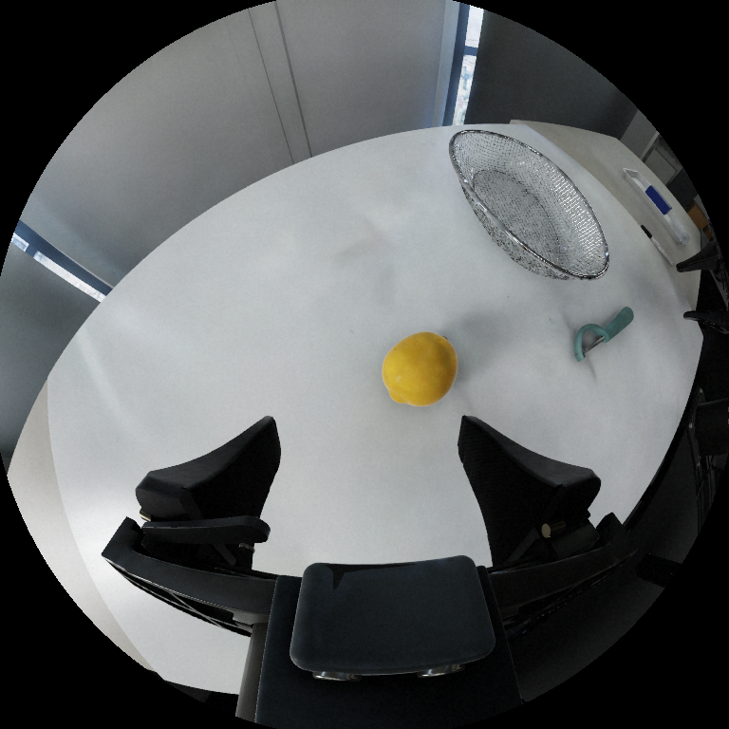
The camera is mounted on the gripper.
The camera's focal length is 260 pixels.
Operator: Which is nearer to the camera, would you say: the spot at x=189, y=383 or the yellow lemon at x=403, y=376?
Robot: the yellow lemon at x=403, y=376
Operator: Work out which of the spot at x=232, y=557 and the spot at x=271, y=513 is closer to the camera.
Robot: the spot at x=232, y=557
Operator: Estimate the camera's range to the silver wire mesh basket at x=487, y=212.
Robot: 20.6 centimetres
Operator: Estimate the distance from the camera to the spot at x=422, y=344.
Robot: 19.0 centimetres
Operator: What's the camera depth reading for the teal peeler at x=626, y=317?
Robot: 22.0 centimetres
Operator: How big is the depth gap between the spot at x=186, y=443 and the spot at x=497, y=529?
Robot: 15.7 centimetres
Operator: Work out how far the yellow lemon at x=403, y=376 is from the teal peeler at x=626, y=317.
Robot: 34.0 centimetres
Operator: In this picture, how far from the camera is the spot at x=252, y=335?
Robot: 25.9 centimetres
